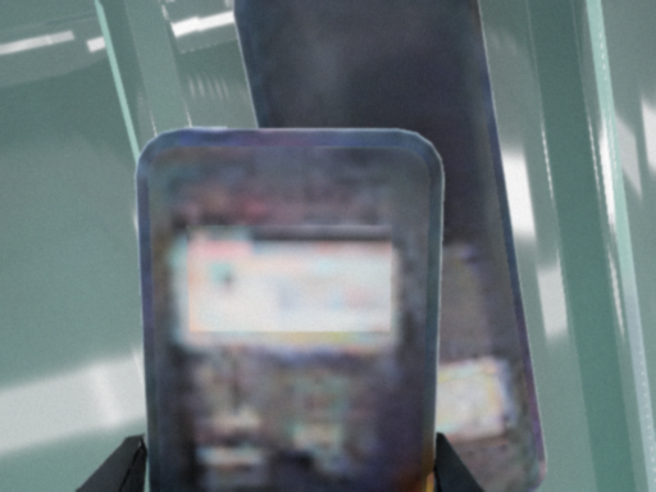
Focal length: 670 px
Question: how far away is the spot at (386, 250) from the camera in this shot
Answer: ~3.9 inches.

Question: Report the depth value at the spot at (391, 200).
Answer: ~3.8 inches.

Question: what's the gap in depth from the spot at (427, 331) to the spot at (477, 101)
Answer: ~1.0 inches.

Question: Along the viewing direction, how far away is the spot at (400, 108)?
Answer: ~5.0 inches.

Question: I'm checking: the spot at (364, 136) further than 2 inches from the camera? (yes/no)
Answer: Yes.

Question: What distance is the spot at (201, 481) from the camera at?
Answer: ~4.1 inches.

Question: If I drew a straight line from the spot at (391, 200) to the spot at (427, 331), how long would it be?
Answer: ~0.8 inches.

